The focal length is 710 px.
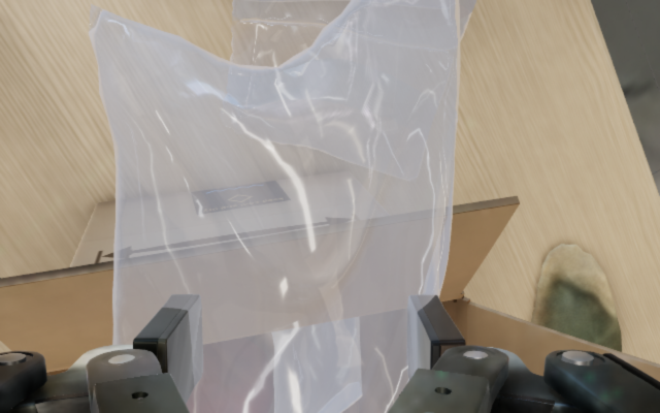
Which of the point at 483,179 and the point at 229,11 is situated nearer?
the point at 229,11

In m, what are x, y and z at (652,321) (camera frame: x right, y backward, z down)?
(0.320, -0.705, 0.114)

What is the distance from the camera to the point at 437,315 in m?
0.16

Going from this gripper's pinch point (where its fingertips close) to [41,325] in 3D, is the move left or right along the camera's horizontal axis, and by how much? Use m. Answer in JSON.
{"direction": "left", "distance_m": 0.101}

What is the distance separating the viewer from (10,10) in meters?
0.51

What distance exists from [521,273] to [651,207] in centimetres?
13.9

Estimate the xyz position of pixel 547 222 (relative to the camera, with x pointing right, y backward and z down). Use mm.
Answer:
(198, -650, 15)

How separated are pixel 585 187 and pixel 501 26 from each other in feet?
0.56

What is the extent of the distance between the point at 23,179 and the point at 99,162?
0.190 ft

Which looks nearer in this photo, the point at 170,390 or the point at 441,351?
the point at 170,390

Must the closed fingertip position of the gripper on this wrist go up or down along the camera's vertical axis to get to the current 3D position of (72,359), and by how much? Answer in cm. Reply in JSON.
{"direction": "down", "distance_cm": 3.5}

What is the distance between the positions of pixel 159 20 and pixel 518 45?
29.4 cm

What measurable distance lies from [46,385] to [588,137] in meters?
0.58

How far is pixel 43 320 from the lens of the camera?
26.1 centimetres

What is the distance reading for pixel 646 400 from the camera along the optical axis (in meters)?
0.11

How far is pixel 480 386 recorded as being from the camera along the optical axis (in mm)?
110

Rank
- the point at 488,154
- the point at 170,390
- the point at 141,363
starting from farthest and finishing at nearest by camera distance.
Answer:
the point at 488,154, the point at 141,363, the point at 170,390

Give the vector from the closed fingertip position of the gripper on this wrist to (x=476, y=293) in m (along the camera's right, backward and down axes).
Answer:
(0.141, -0.470, 0.050)

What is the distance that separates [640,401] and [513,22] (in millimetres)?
522

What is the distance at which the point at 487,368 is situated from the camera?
0.13 metres

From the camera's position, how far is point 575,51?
2.003ft

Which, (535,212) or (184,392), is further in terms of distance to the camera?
(535,212)

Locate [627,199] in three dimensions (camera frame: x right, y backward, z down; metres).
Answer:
(0.277, -0.661, -0.006)

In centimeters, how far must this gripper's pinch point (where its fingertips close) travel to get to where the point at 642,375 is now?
8.7

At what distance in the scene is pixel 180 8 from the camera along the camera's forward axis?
0.54 metres

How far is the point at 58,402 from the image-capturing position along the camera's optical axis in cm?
12.6

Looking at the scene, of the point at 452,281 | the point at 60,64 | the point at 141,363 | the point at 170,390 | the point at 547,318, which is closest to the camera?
the point at 170,390
